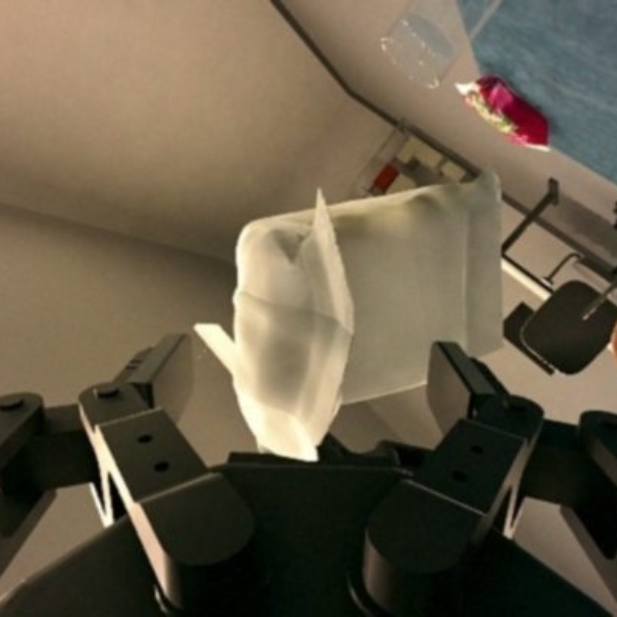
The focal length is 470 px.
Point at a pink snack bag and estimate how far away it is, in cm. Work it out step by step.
Pixel: (482, 97)
Endpoints: (494, 126), (520, 97)
Size in the image = √((520 − 494)² + (126 − 97)²) = 39 px
True size ≈ 5.5 cm
Distance from the camera = focal length × true size ÷ size in the image = 470 × 5.5 ÷ 39 = 66.3 cm
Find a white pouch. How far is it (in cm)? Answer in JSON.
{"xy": [383, 267], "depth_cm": 21.2}
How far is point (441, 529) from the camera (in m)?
0.060
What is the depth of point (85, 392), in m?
0.107
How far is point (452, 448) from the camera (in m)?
0.081
